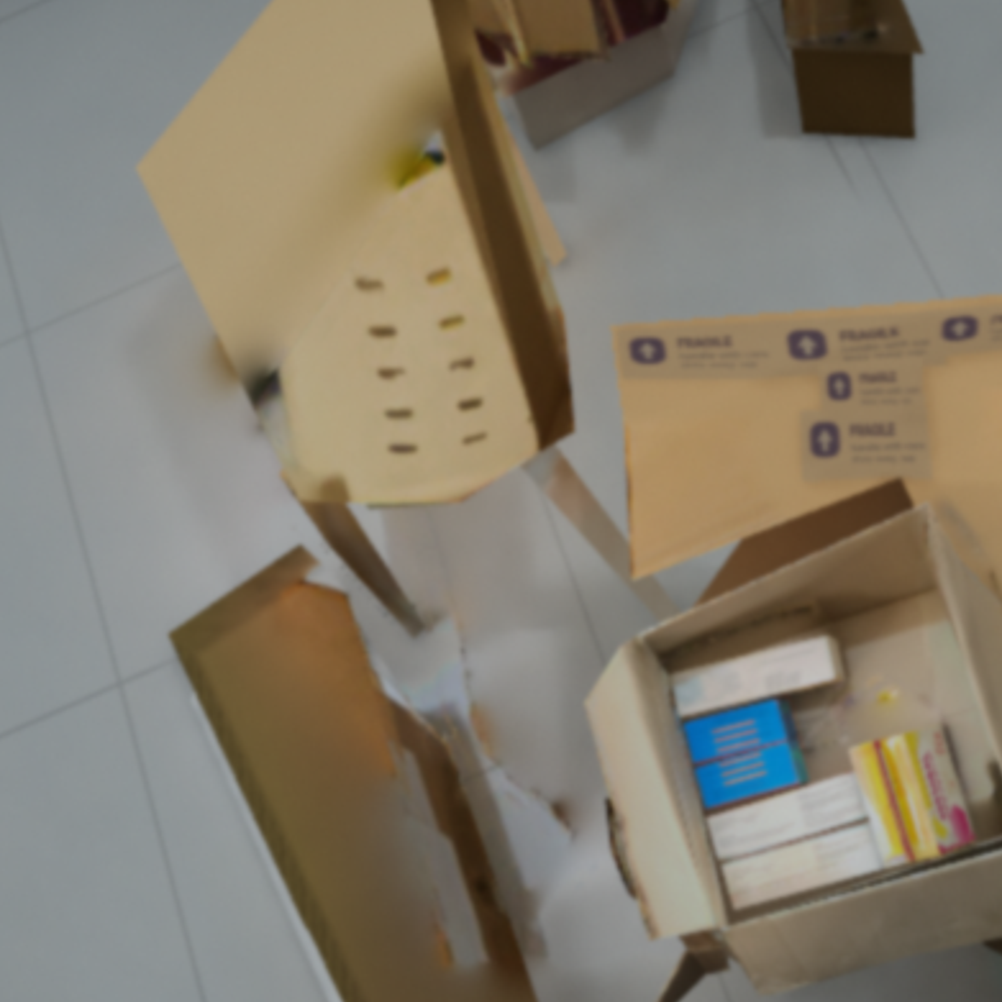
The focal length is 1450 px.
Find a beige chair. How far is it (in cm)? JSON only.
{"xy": [442, 365], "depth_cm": 152.7}
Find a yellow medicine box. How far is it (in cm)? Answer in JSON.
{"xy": [887, 811], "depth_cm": 121.0}
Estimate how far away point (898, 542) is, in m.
1.272
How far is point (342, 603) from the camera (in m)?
1.823
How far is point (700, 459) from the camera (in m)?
1.339
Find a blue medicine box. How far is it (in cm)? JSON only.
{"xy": [721, 777], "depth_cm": 126.4}
